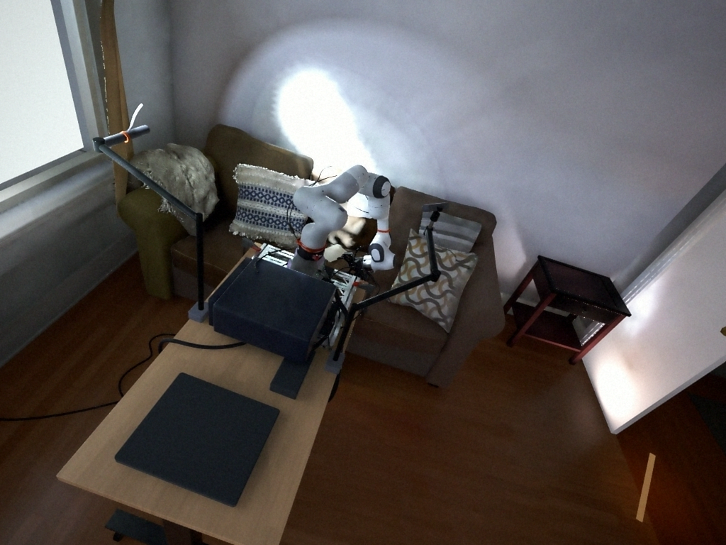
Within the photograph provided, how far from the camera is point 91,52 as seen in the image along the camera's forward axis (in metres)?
1.65

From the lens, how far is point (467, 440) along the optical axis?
217.5 cm

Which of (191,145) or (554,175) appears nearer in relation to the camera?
(554,175)

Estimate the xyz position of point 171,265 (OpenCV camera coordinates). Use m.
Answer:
(-1.123, -0.044, 2.180)

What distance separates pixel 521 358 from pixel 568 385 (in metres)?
0.37

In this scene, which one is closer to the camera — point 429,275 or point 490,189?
point 429,275

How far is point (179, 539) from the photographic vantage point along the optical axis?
126.2cm

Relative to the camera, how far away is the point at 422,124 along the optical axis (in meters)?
2.35

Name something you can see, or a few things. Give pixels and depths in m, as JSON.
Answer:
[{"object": "dark rectangular case", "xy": [269, 299], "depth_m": 1.364}]

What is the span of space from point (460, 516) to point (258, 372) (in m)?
1.32

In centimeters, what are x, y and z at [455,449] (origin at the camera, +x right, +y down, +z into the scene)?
(52.7, 100.7, 211.1)

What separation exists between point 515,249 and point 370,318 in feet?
4.63

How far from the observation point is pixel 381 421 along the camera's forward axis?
6.951 ft

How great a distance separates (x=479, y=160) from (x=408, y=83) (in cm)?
67.4

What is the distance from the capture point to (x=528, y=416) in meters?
2.42

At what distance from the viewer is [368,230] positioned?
2.43m

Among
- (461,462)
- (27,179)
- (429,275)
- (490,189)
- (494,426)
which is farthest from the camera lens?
(490,189)

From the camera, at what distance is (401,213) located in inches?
94.30
